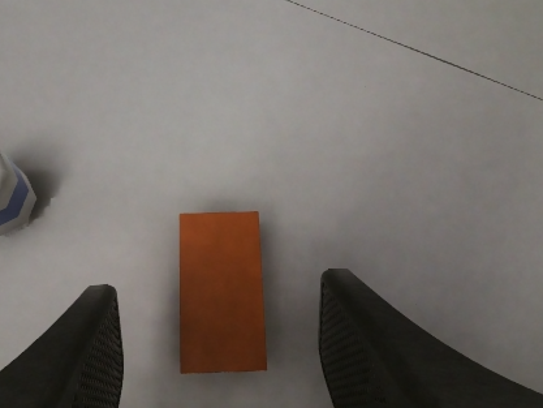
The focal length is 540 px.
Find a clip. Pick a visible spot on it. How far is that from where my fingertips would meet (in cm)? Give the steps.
Where the fingertips would meet: at (221, 311), depth ~ 12.4 cm
Clip: at (206, 338), depth ~ 15.1 cm
Forward = object depth - fingertip depth = 15.1 - 12.4 = 2.7 cm
Right of the fingertips ~ -0.5 cm
Down from the fingertips ~ 1.3 cm
Distance = sqrt(forward**2 + right**2 + down**2) = sqrt(2.7**2 + (-0.5)**2 + 1.3**2) = 3.0 cm
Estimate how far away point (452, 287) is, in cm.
18.0
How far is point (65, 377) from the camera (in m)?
0.08
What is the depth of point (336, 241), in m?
0.18
